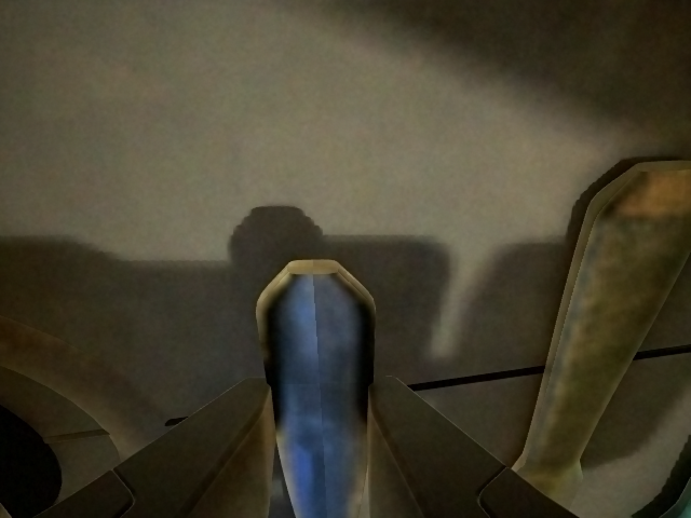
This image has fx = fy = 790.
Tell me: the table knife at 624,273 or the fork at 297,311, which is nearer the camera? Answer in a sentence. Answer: The nearer one is the fork.
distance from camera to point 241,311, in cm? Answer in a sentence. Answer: Its depth is about 13.4 cm.
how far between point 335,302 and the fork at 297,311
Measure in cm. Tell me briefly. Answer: ~0.5 cm
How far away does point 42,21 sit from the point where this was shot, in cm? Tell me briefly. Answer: 9.3 cm, roughly.
